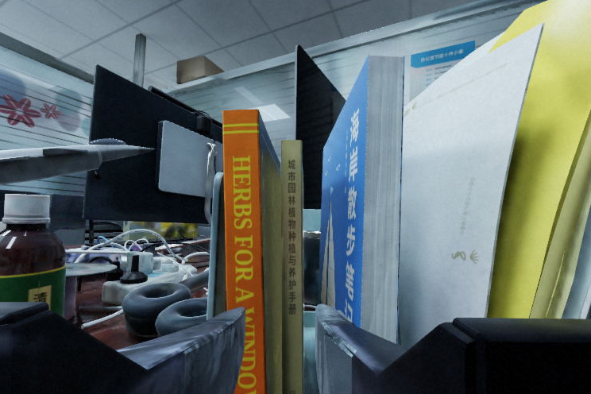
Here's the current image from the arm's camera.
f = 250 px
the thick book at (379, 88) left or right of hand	right
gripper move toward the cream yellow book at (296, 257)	1 cm to the right; 2 cm up; 5 cm forward
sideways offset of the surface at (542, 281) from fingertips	11 cm to the right
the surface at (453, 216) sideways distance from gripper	9 cm to the right
